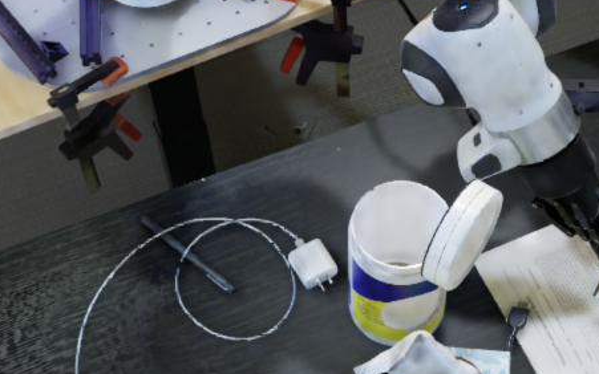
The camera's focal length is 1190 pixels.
Out of the point at [452, 181] and the point at [464, 196], closest to the camera is the point at [464, 196].
The depth of the point at [461, 116] is 1.51 metres.
Ranking the point at [488, 9] and the point at [7, 296] by depth, the farther comes out as the point at [7, 296].
